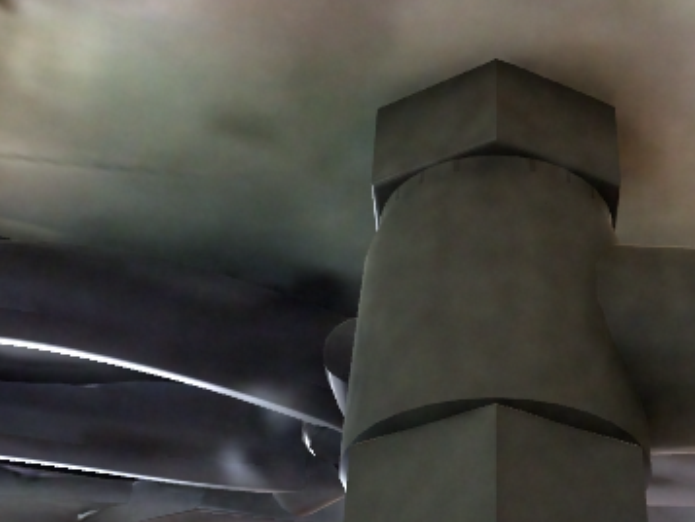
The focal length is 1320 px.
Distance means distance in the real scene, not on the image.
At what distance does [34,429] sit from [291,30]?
85 mm

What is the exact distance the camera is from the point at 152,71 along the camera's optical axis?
139mm

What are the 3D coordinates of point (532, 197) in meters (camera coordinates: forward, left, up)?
(0.125, -0.018, 0.006)

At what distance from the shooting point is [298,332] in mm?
168

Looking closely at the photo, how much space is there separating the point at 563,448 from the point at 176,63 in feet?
0.188

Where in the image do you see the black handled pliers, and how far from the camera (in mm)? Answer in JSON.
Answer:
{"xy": [236, 341], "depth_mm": 164}

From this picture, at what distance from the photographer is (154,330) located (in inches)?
6.42

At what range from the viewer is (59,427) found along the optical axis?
19.2cm

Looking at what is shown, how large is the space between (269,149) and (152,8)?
0.080 ft

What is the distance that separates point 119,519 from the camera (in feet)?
0.677

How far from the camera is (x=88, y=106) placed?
0.145 m

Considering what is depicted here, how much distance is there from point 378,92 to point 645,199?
0.116ft

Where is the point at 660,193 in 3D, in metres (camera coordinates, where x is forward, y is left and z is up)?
(0.150, -0.036, 0.008)

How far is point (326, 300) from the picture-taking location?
0.174 metres

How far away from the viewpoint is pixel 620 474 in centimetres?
11.2
